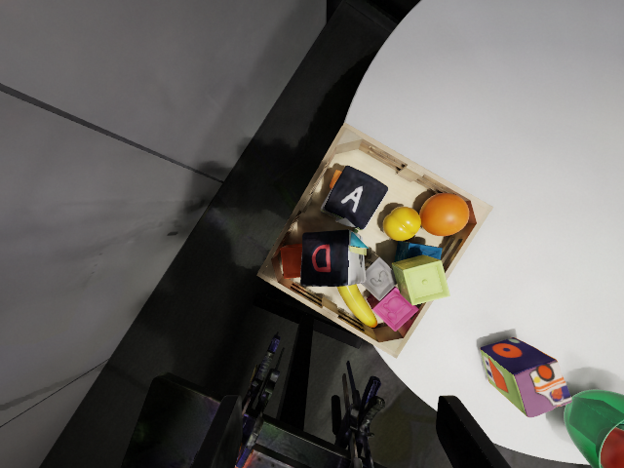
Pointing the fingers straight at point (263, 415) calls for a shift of 10 centimeters left and 29 centimeters down.
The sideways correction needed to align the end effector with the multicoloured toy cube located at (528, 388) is 32 centimeters right.
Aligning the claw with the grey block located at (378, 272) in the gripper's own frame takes 10 centimeters right and 2 centimeters down.
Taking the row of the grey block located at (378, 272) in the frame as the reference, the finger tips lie below it.
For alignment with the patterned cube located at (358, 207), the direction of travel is right.
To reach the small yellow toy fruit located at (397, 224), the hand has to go right.
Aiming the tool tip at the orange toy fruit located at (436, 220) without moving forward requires 19 centimeters right and 7 centimeters up.
